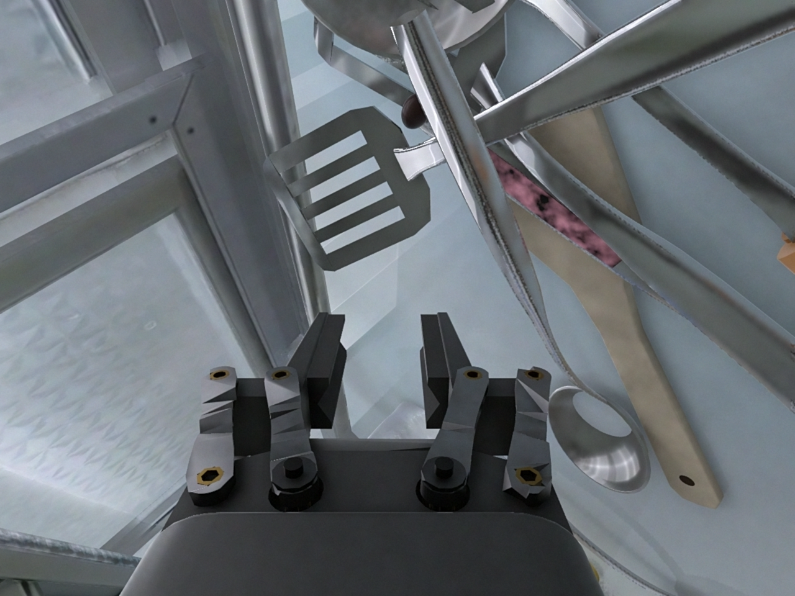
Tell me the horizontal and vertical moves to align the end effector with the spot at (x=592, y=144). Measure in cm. 8.8 centimetres to the right and 8.3 centimetres up
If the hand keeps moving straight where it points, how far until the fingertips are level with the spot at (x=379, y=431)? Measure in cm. 28.3 centimetres
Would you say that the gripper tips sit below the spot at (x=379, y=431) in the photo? no
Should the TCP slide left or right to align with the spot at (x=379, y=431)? left
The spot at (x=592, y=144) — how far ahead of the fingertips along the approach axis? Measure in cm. 1.2 centimetres
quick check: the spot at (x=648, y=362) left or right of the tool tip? right
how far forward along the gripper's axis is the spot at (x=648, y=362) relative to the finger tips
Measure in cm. 2.5 centimetres
